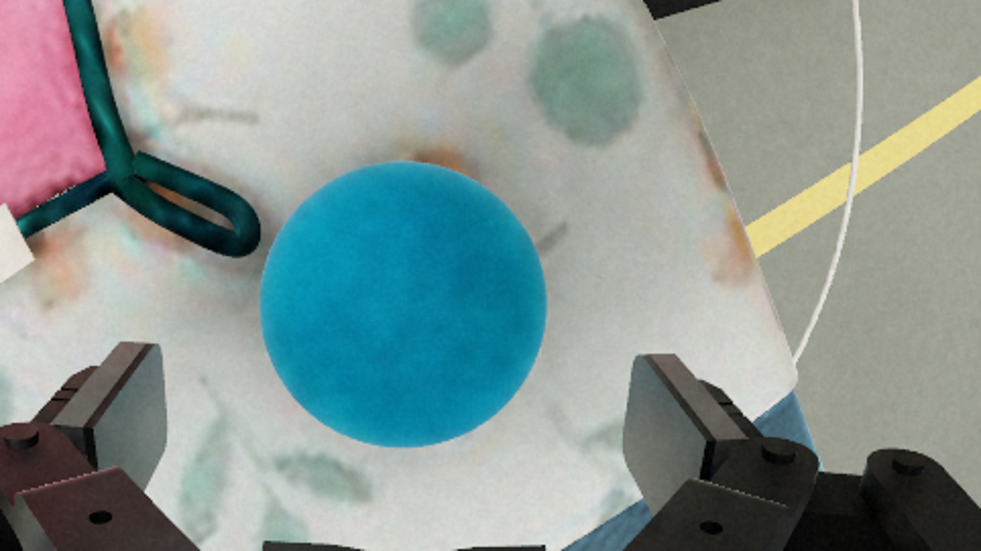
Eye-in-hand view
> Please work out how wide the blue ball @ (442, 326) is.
5.7 cm
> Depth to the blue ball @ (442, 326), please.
14.5 cm
